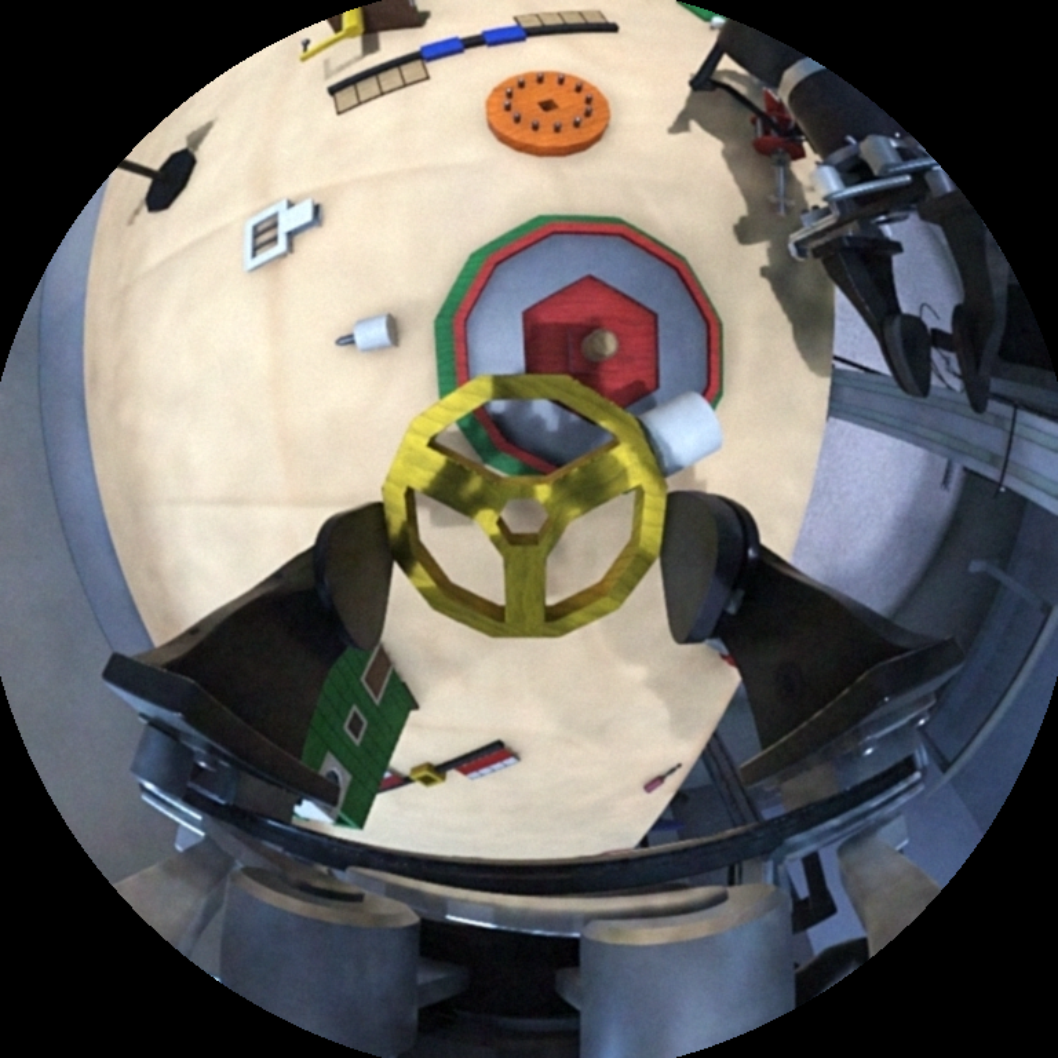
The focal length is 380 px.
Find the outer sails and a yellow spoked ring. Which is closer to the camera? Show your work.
Outer sails: at (478, 759), depth ≈ 33.0 cm
Yellow spoked ring: at (466, 491), depth ≈ 10.6 cm
Compare the depths: 10.6 < 33.0
Closer: yellow spoked ring
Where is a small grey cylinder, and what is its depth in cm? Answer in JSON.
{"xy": [372, 335], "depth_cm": 17.8}
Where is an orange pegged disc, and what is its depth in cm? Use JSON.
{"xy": [515, 121], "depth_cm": 12.9}
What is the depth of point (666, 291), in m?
0.165
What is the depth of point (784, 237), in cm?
16.3
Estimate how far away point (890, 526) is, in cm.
102.3
